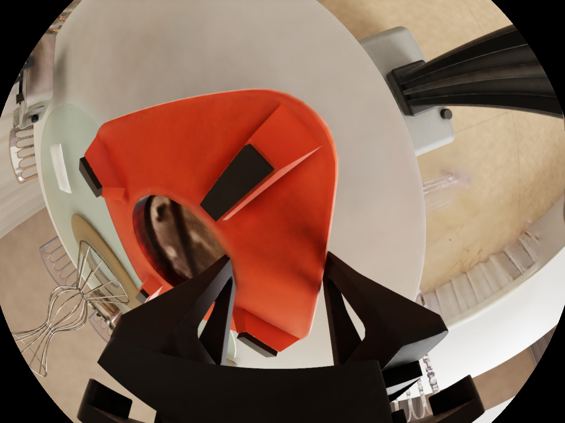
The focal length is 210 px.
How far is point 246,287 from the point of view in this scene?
0.11m

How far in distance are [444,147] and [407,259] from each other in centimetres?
87.4

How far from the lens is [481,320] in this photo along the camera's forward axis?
2.313ft

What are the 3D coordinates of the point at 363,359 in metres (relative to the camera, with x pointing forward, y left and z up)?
(0.054, -0.028, -0.051)

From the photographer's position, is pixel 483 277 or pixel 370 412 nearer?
pixel 370 412

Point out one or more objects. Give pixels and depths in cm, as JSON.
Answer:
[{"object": "wire frame decoration", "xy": [80, 291], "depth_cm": 35.2}, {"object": "grey chair", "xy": [106, 335], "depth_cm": 87.2}, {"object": "orange stove", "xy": [269, 150], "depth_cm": 5.9}]

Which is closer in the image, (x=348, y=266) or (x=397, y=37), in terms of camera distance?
(x=348, y=266)

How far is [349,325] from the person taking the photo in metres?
0.09

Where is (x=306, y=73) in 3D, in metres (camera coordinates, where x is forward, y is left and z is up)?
(0.143, -0.020, 0.115)

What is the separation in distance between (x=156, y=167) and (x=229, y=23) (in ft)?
0.53

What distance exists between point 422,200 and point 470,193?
3.396 feet

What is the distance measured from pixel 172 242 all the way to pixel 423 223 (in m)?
0.23

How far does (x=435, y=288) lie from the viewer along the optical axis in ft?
3.47

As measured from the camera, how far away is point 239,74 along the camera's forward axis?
0.506 ft

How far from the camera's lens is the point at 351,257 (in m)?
0.21

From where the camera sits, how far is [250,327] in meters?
0.12

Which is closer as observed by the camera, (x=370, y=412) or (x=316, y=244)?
(x=370, y=412)

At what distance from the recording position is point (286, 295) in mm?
107
